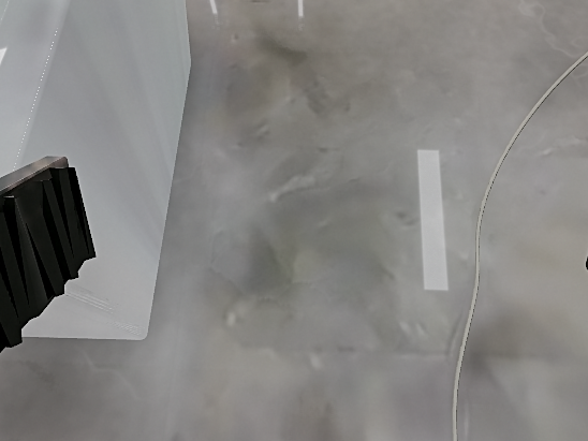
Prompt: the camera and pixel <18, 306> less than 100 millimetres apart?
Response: yes

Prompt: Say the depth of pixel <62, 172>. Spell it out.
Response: eighty-two millimetres

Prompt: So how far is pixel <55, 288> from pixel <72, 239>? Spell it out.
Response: ten millimetres

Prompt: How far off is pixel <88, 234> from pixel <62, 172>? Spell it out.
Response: fifteen millimetres

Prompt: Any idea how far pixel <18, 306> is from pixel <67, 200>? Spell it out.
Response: twenty millimetres

